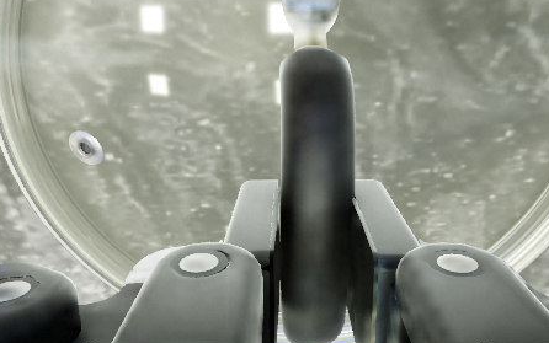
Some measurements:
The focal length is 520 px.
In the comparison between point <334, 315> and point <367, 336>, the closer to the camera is point <367, 336>.
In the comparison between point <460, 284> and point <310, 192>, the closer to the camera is point <460, 284>.
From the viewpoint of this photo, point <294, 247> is 8.6 cm away.
